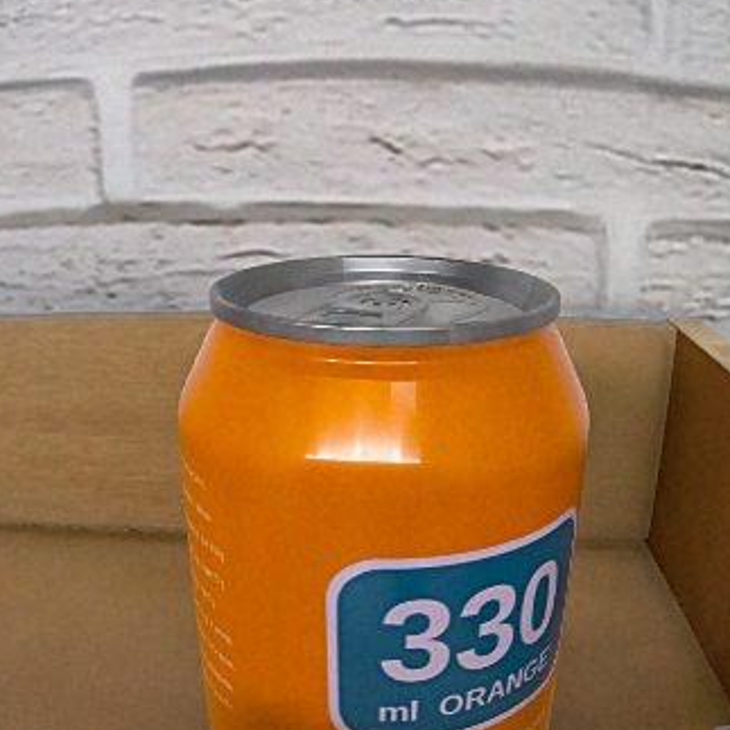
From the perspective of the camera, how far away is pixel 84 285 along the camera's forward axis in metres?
0.293

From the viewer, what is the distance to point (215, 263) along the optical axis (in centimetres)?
28.6

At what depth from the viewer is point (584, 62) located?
25.4 centimetres

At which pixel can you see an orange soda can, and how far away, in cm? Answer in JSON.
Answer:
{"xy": [380, 378], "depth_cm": 10.7}

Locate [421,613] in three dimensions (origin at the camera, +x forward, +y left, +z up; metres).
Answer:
(0.111, -0.008, -0.034)

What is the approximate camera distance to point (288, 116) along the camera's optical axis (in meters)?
0.268

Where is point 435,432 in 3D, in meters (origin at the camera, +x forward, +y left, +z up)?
(0.107, -0.009, -0.009)

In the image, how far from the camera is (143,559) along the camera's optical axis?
0.896 ft

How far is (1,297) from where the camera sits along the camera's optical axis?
29.7cm

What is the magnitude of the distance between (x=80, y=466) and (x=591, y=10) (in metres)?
0.228

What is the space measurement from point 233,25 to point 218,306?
174 millimetres

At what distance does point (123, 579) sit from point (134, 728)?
74 millimetres

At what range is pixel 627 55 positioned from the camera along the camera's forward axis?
0.825 feet

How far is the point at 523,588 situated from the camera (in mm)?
117
